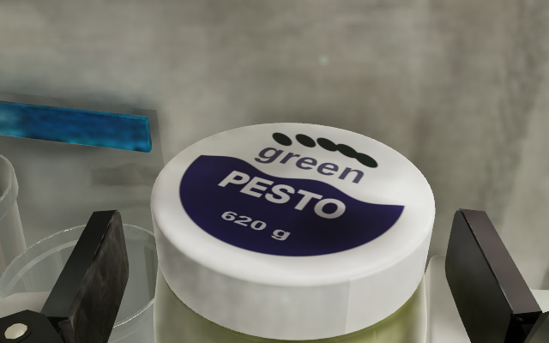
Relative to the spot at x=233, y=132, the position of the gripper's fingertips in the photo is lower.
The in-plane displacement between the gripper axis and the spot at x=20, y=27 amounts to 111 mm left and 24 mm up.
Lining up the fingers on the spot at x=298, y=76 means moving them 6 mm right and 13 mm up.
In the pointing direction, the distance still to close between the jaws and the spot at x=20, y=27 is 103 mm.
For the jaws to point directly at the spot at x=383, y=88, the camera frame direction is up.
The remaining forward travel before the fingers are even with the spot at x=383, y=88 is 66 mm.
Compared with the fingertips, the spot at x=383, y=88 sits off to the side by 38 mm right.
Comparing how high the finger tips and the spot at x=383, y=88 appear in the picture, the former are lower.
